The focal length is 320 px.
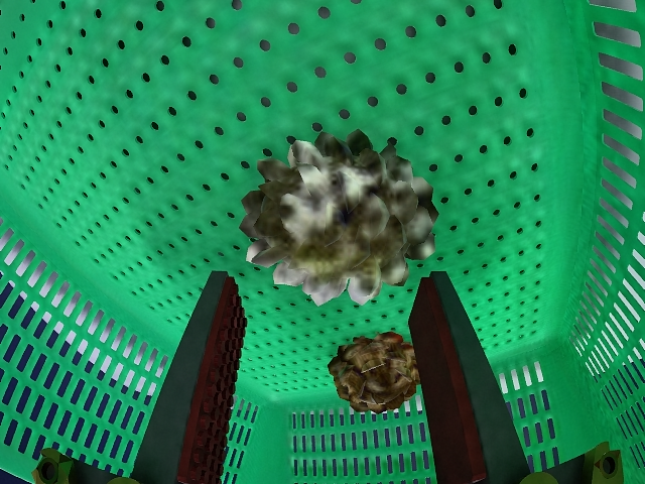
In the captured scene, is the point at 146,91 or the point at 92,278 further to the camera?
the point at 92,278

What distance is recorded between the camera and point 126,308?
5.24 inches

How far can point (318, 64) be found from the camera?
0.202 feet

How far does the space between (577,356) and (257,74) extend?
0.185 metres

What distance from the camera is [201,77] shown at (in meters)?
0.063

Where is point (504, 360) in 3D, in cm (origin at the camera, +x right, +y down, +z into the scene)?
(10.4, 6.8, 15.2)

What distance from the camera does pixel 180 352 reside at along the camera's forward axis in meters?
0.064

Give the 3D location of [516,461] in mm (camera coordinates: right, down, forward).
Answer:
(38, 43, 43)

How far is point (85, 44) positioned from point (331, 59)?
0.065m

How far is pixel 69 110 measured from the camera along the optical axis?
0.070 metres

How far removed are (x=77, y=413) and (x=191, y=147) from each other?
130 millimetres

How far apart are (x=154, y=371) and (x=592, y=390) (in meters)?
0.230

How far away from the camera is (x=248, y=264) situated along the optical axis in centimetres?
10.7

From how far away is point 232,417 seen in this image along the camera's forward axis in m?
0.176

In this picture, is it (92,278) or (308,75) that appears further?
(92,278)

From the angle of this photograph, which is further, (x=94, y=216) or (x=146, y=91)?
(x=94, y=216)

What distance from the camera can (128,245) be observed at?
0.342 ft
